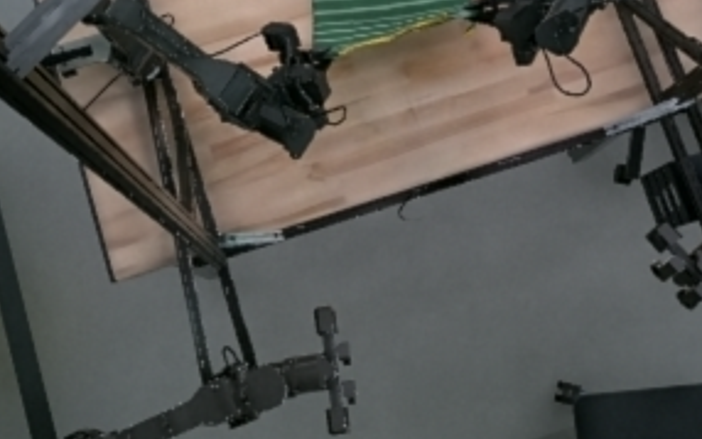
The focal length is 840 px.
- Of point 420,190 and point 92,388, which lies nearer to the camera?
A. point 420,190 B. point 92,388
- A.
- Which of point 362,111 or point 430,327 is the shorter distance from the camera?
A. point 430,327 B. point 362,111
- B.
- Of point 440,94 and point 47,393, which is a longer way from the camera?
A. point 47,393 B. point 440,94
- A.
- What is the direct line distance between point 430,327 and point 92,388?
A. 4.0 metres B. 0.9 metres C. 1.5 metres D. 2.5 metres
- B.
